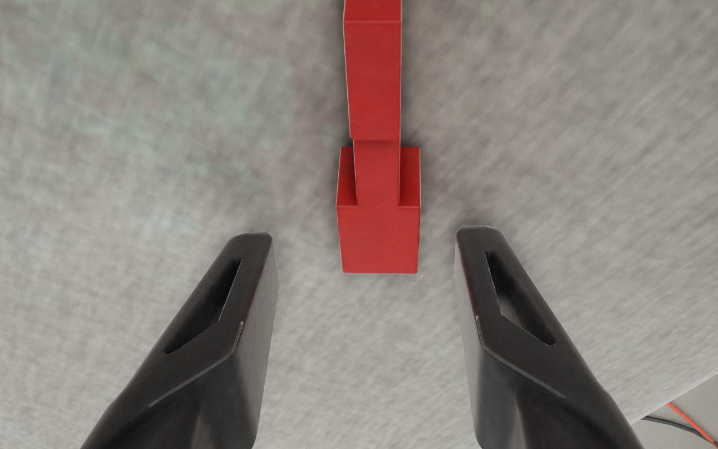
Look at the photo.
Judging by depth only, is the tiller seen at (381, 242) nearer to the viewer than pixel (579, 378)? No
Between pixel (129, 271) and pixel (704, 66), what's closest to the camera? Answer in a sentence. In the comparison between pixel (129, 271) and pixel (704, 66), the closer to the camera is pixel (704, 66).
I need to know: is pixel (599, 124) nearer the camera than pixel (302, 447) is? Yes
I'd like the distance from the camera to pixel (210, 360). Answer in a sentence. Along the camera's viewing axis, pixel (210, 360) is 72 mm out.
